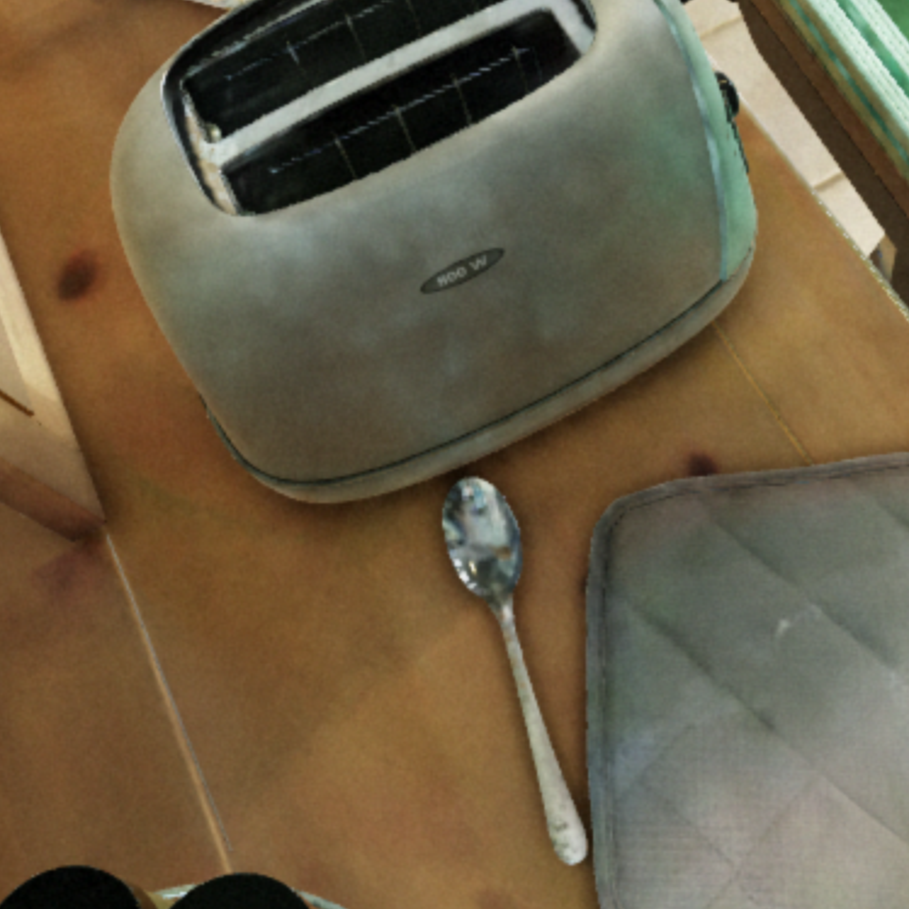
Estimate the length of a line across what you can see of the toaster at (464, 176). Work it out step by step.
Actual size: about 24.2 cm
Edges: (160, 329), (706, 56)
Size in pixels = sqrt((706 - 160)^2 + (329 - 56)^2) = 610 px
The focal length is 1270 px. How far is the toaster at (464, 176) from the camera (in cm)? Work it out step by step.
Depth = focal length * actual size / size in pixels = 1270 * 24.2 / 610 = 50.4 cm
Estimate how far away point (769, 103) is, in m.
1.79
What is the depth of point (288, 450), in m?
0.56
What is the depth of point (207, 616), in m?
0.60
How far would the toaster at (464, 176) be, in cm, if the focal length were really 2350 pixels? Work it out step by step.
Depth = focal length * actual size / size in pixels = 2350 * 24.2 / 610 = 93.2 cm
